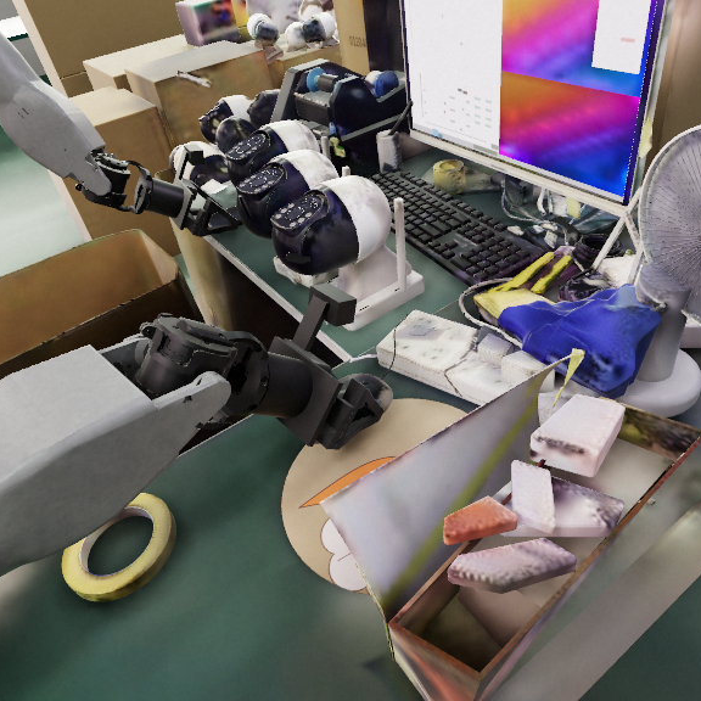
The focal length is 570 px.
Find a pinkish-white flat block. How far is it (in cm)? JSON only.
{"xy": [506, 570], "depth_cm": 35.4}
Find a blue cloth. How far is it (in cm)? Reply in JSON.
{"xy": [628, 325], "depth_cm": 51.1}
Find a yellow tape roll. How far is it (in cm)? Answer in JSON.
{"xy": [158, 543], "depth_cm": 53.2}
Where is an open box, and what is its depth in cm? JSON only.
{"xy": [458, 652], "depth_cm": 43.2}
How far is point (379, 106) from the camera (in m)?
1.11
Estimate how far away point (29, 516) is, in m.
0.35
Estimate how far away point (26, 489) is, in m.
0.34
